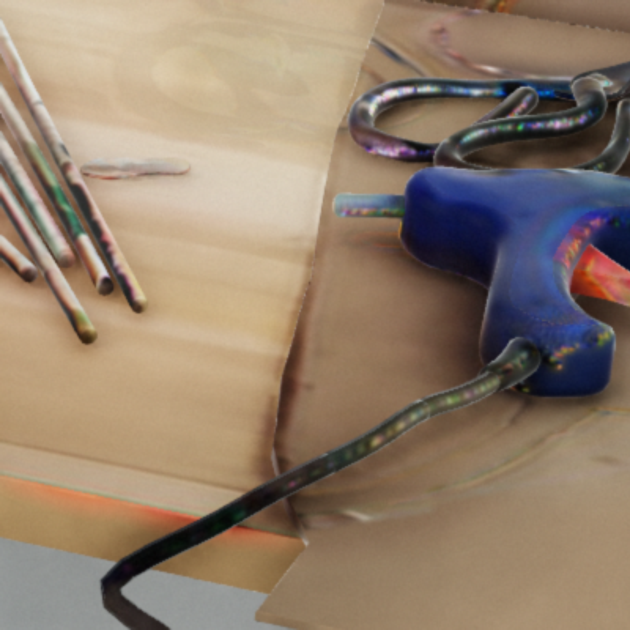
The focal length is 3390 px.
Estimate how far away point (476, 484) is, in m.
0.88
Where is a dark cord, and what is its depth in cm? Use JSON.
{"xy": [295, 474], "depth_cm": 85.2}
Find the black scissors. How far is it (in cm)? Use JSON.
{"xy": [369, 137], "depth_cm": 106.0}
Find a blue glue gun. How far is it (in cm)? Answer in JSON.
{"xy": [526, 226], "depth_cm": 97.5}
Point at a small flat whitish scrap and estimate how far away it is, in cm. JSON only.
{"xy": [106, 170], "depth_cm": 102.6}
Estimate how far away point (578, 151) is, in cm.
109.0
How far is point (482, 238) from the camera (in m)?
0.98
